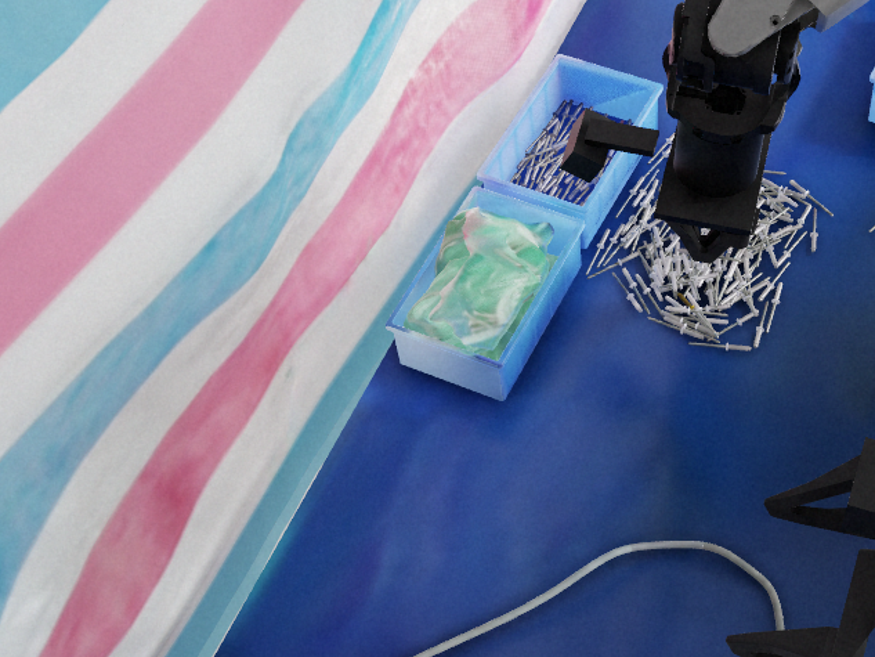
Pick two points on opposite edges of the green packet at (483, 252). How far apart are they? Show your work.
True size ≈ 8.2 cm
Endpoints: (441, 244), (550, 265)
Size in the image = √((550 − 441)² + (265 − 244)²) = 111 px
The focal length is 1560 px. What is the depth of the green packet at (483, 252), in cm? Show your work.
Depth = focal length × true size / size in the image = 1560 × 8.2 / 111 = 115.2 cm
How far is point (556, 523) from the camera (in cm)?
108.3
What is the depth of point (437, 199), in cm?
129.6
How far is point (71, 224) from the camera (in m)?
0.860
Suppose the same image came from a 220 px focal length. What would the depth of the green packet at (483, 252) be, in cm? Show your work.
Depth = focal length × true size / size in the image = 220 × 8.2 / 111 = 16.3 cm
